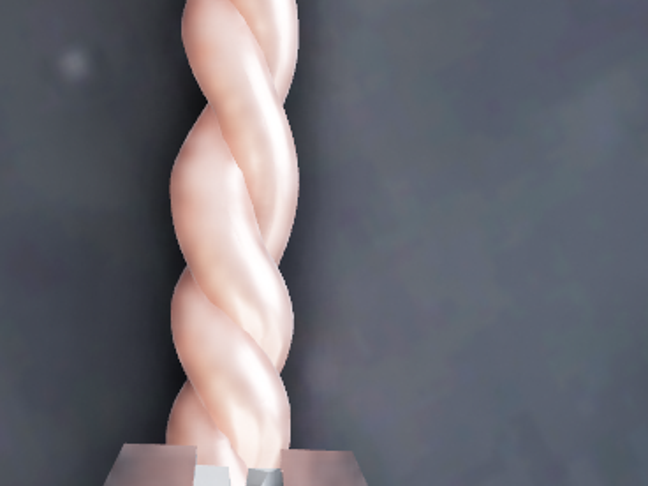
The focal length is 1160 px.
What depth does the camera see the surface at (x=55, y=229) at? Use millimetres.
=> ~114 mm
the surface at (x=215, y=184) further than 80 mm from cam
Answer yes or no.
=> yes
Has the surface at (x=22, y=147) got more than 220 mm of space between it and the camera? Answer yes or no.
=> no
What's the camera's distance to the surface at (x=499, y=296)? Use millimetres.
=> ~116 mm
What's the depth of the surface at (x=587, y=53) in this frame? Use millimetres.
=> ~121 mm
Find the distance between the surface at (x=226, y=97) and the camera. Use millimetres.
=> ~106 mm
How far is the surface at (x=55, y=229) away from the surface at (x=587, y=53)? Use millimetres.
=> ~57 mm
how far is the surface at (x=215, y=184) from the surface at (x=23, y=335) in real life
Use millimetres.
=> ~25 mm
